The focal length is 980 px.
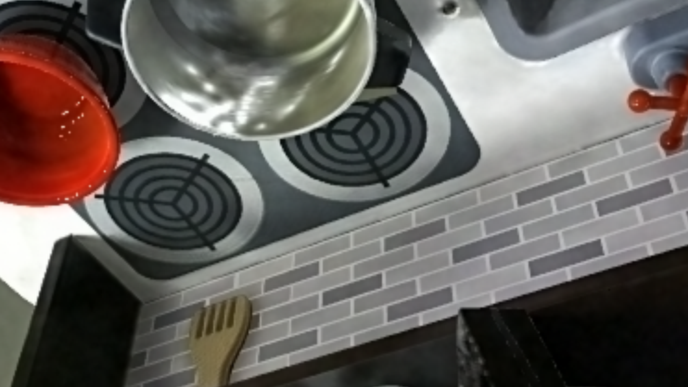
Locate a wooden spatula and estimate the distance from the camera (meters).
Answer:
(217, 360), 0.624 meters

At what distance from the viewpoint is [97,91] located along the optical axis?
52.2 centimetres

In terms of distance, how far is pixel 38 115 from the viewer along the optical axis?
1.904 ft

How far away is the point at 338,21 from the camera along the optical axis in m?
0.534

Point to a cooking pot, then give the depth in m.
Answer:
[206,24], 0.536 m

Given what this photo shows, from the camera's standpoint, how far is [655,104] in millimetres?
502

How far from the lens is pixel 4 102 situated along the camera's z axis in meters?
0.573

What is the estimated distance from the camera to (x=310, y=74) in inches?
21.36
